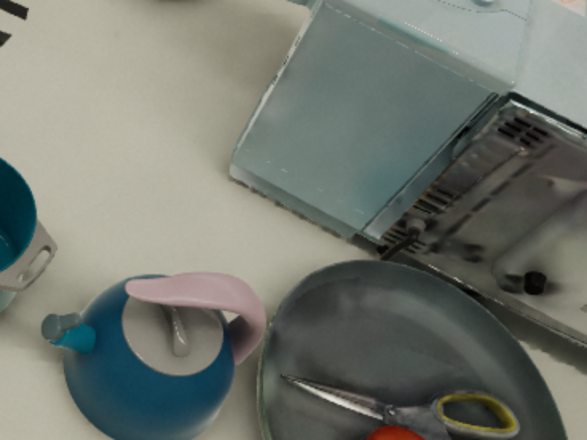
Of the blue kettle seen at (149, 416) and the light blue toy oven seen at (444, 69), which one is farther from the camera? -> The light blue toy oven
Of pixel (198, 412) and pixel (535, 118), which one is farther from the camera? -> Pixel (535, 118)
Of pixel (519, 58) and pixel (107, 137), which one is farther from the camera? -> Pixel (107, 137)
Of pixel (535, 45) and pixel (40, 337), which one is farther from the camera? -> Pixel (535, 45)
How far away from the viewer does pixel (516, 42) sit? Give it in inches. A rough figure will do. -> 21 inches
